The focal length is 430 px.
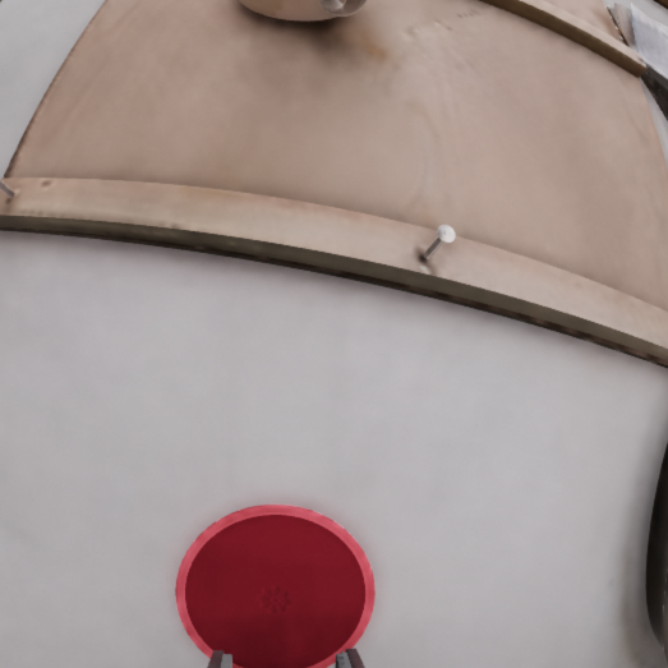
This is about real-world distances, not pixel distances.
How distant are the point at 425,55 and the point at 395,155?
95 mm

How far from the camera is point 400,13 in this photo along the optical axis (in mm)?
245

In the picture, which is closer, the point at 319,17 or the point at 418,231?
the point at 418,231

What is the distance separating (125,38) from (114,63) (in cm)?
2.6

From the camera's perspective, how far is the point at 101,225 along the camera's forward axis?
173 millimetres

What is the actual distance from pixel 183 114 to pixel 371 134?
10.3 cm

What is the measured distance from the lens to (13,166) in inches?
7.34

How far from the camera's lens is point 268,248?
18.2cm

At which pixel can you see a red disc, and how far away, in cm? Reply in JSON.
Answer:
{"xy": [309, 595], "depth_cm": 16.5}

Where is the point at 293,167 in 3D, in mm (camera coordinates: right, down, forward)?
(-19, -84, 204)

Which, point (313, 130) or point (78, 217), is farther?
point (313, 130)

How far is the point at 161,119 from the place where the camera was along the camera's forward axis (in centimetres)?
20.2

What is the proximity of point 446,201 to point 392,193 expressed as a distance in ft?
0.096

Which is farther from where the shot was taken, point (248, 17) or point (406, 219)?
point (248, 17)

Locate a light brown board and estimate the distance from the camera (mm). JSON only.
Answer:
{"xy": [392, 115], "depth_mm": 220}

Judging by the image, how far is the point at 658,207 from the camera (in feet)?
0.792

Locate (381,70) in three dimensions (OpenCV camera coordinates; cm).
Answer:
(3.4, -16.1, 22.7)

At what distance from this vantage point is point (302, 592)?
0.165 meters

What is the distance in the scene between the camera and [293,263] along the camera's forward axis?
0.635 feet
